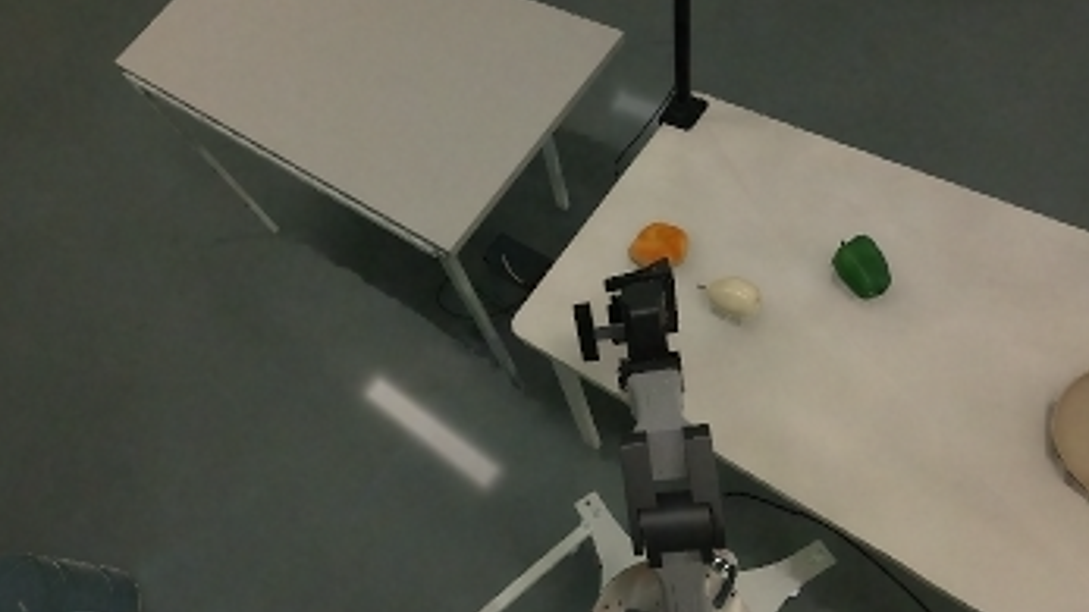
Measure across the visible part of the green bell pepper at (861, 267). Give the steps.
Real size: about 9.9 cm
Opposite edges: (848, 241), (877, 297)
Size in the image = sqrt((877 - 848)^2 + (297 - 241)^2) = 63 px
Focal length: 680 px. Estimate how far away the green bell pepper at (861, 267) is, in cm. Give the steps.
Depth = focal length * real size / size in the image = 680 * 9.9 / 63 = 106.9 cm
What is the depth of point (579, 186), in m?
2.21
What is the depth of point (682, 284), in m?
1.18
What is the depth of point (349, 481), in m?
2.04
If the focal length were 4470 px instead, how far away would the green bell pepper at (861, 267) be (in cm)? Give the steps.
Depth = focal length * real size / size in the image = 4470 * 9.9 / 63 = 702.4 cm
